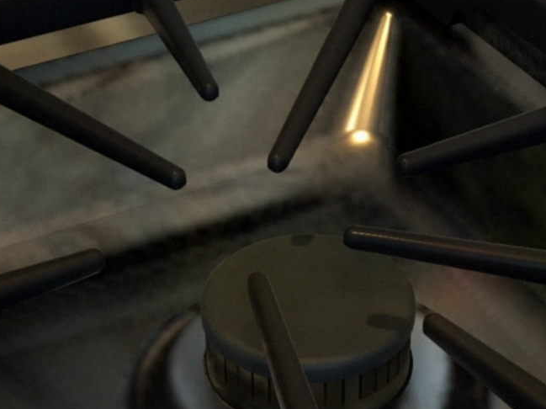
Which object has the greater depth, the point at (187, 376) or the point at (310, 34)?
The point at (310, 34).
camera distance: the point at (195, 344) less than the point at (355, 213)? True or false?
True.
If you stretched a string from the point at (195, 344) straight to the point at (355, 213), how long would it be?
105 mm.
